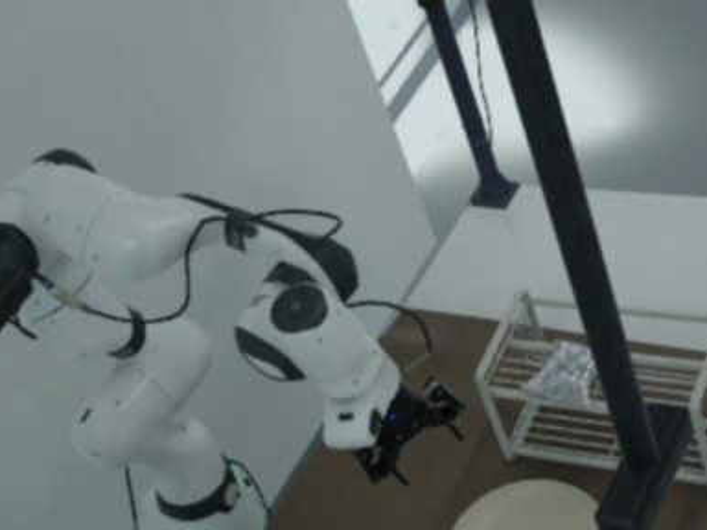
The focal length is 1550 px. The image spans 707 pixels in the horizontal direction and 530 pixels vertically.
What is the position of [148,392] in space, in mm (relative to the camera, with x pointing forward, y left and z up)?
(2178, 288, -180)

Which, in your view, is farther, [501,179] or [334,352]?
[501,179]

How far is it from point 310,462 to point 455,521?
275 mm

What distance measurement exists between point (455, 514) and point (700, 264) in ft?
1.87

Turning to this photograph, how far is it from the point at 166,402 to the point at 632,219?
2.740 ft

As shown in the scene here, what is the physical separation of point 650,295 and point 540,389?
0.39m

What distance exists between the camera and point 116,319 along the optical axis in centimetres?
207.8

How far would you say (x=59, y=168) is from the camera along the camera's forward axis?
76.79 inches

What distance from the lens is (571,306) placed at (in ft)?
7.18

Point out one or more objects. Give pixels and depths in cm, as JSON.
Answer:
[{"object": "white dish rack", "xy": [700, 385], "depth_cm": 197.9}]

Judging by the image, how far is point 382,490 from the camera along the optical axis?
2.27 m

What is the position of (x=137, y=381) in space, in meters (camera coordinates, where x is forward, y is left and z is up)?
(2.181, 0.304, -0.164)

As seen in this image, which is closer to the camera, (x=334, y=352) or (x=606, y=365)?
(x=606, y=365)

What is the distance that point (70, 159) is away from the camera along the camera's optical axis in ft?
6.74

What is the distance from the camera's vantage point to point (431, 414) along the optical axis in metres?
1.96

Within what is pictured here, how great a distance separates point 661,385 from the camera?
7.374 feet

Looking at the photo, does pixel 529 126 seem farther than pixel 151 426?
No

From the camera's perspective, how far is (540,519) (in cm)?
213.0
